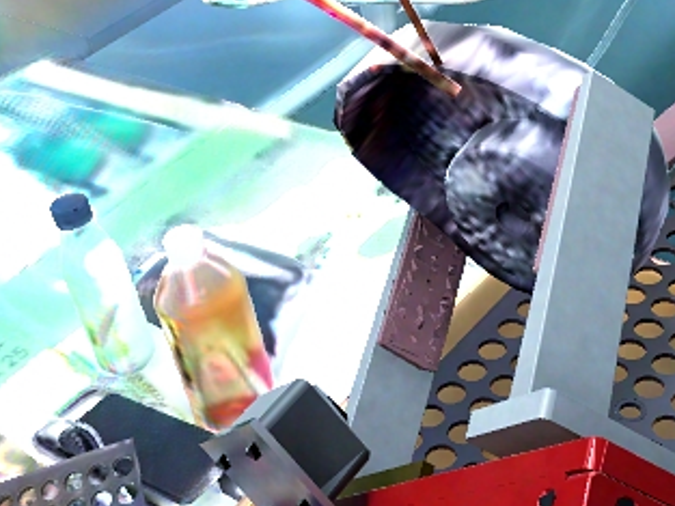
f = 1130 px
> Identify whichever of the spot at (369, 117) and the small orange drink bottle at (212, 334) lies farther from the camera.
The small orange drink bottle at (212, 334) lies farther out.
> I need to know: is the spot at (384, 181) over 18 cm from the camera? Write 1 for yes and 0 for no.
1
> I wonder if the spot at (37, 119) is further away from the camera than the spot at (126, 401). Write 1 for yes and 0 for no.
1
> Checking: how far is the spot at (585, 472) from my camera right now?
18.4 cm from the camera.
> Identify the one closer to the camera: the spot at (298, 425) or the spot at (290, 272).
The spot at (298, 425) sits closer.
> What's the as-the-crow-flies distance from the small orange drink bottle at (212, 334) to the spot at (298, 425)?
Close to 54.9 cm.
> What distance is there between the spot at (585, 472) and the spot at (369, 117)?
roughly 15.3 cm
